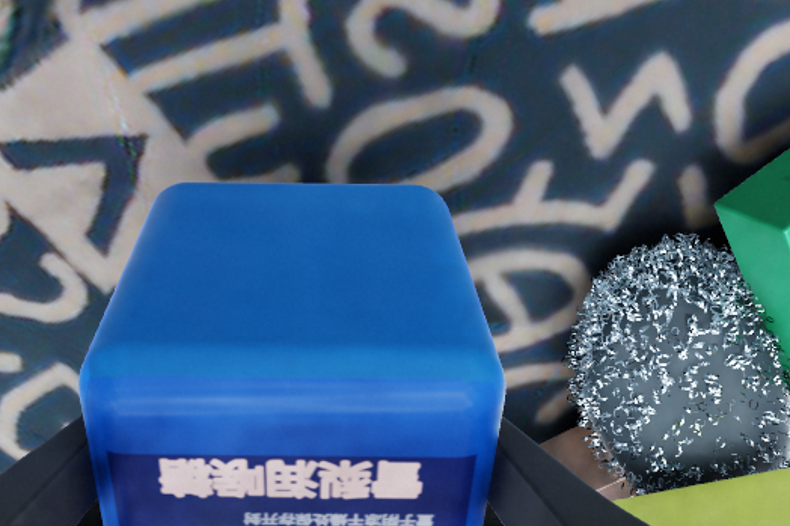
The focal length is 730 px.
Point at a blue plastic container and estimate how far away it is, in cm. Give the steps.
Location: (241, 374)
Edges: (82, 411), (501, 411)
Size in the image = 501 - 82 = 419 px
Physical size: about 4.9 cm
Depth = focal length * physical size / size in the image = 730 * 4.9 / 419 = 8.5 cm
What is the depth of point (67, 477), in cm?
8.7
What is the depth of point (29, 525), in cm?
7.7
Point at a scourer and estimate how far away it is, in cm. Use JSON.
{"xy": [715, 388], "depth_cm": 16.3}
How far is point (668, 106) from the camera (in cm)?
16.2
